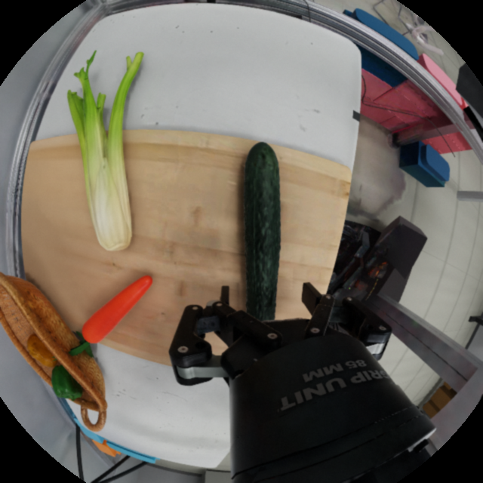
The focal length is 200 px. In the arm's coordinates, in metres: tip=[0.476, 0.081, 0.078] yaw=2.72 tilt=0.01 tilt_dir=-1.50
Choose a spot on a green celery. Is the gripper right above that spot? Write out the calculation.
Green celery: at (109, 181)
Going straight down, the gripper lands at: (265, 288)
Gap right in the image ≈ -0.179 m
Gap up in the image ≈ 0.123 m
Image right, in the arm's axes = (cos(yaw), sin(yaw)) = (cos(2.72), sin(2.72)) = (-0.912, 0.409)
Image up, in the arm's axes = (-sin(yaw), cos(yaw)) = (-0.409, -0.912)
Move = gap right × image right + gap up × image up = -0.179 × (-0.912, 0.409) + 0.123 × (-0.409, -0.912) = (0.113, -0.185) m
New position = tip + move = (0.476, 0.081) + (0.113, -0.185) = (0.589, -0.104) m
Distance to move = √(0.113² + (-0.185)²) = 0.217 m
Lined up (within 0.02 m)? 0.217 ≥ 0.02, so no
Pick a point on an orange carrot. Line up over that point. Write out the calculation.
Orange carrot: at (119, 305)
Going straight down, the gripper lands at: (265, 288)
Gap right in the image ≈ -0.187 m
Gap up in the image ≈ -0.035 m
Image right, in the arm's axes = (cos(yaw), sin(yaw)) = (cos(2.72), sin(2.72)) = (-0.912, 0.409)
Image up, in the arm's axes = (-sin(yaw), cos(yaw)) = (-0.409, -0.912)
Move = gap right × image right + gap up × image up = -0.187 × (-0.912, 0.409) + (-0.035) × (-0.409, -0.912) = (0.185, -0.045) m
New position = tip + move = (0.476, 0.081) + (0.185, -0.045) = (0.661, 0.036) m
Distance to move = √(0.185² + (-0.045)²) = 0.190 m
Lined up to begin with (within 0.02 m)? 0.190 ≥ 0.02, so no
